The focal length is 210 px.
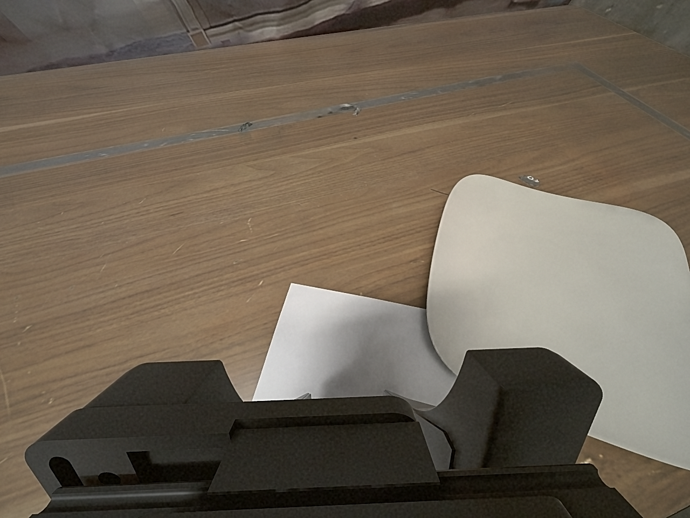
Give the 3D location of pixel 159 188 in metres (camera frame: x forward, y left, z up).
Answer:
(0.251, 0.220, 0.084)

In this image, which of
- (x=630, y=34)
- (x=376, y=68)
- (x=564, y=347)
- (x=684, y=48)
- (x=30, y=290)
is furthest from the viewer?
(x=630, y=34)

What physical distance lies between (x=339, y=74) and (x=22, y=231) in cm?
46.4

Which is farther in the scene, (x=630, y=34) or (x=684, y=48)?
(x=630, y=34)

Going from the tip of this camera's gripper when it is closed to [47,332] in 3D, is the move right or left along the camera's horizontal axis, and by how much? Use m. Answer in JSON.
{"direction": "left", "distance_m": 0.253}

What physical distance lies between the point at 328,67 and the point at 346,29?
171mm

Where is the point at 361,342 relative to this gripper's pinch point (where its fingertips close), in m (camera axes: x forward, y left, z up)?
(0.033, -0.012, 0.023)

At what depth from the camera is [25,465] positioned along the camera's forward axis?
0.141 metres

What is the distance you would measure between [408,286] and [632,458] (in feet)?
0.593

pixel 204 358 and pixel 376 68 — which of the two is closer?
pixel 204 358

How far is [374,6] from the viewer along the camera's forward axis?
1.452 ft

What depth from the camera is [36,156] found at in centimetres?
27.6

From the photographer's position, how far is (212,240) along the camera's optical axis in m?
0.219

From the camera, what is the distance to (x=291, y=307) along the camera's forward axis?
18.6cm

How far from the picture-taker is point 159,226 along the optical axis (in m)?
0.227

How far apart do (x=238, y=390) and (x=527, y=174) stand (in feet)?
1.249

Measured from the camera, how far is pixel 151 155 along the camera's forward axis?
277mm

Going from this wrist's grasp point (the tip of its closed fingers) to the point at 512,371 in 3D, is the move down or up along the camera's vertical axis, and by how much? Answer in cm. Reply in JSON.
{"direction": "up", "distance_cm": 6.9}

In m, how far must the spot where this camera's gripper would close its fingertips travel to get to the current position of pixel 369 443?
0.127

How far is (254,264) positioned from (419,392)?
0.586ft

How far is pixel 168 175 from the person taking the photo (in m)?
0.260

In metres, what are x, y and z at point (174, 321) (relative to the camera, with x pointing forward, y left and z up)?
(0.183, 0.147, -0.054)

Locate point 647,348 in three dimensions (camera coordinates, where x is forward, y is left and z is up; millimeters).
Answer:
(166, -237, -70)

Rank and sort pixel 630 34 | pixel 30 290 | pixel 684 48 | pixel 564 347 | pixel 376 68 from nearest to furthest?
1. pixel 564 347
2. pixel 30 290
3. pixel 376 68
4. pixel 684 48
5. pixel 630 34

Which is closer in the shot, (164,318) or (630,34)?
(164,318)

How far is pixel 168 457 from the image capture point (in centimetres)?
3.5

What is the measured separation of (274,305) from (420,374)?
133 mm
